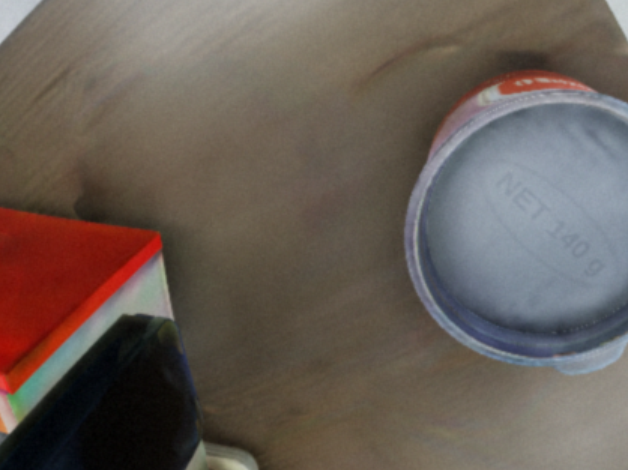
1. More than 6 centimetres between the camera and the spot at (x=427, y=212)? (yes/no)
Yes.
